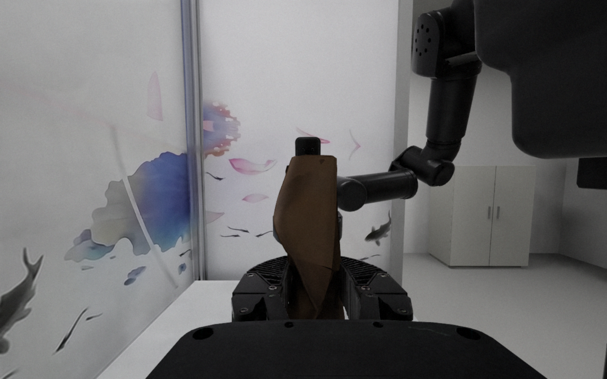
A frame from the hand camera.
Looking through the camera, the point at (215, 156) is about 77 cm away.
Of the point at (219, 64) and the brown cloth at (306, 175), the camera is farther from the point at (219, 64).
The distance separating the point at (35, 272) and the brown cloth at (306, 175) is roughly 45 cm.
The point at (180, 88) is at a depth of 70 cm.
